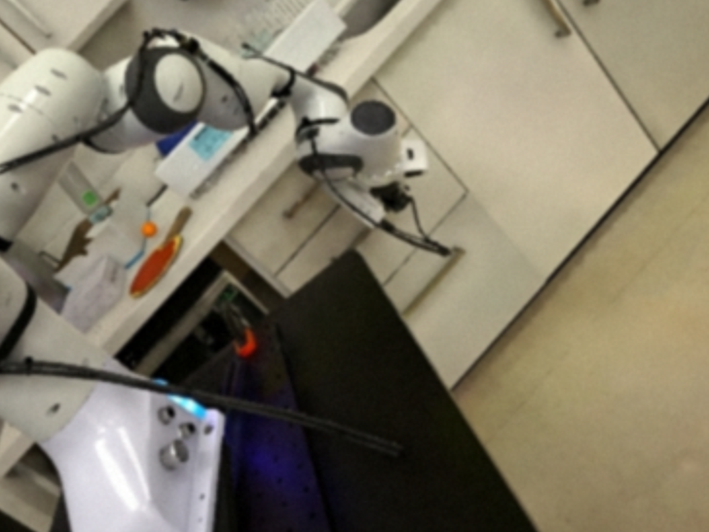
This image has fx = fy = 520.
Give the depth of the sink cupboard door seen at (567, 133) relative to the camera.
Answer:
56.1 inches
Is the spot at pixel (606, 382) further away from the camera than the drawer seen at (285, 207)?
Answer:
Yep
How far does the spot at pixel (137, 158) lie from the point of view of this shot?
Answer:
57.8 inches
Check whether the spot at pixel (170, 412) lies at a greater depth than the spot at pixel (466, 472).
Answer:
Yep
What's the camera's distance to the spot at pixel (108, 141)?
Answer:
23.2 inches
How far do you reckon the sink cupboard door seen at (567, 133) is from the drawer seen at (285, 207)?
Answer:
29.1 inches
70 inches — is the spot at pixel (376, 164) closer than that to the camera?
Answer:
Yep
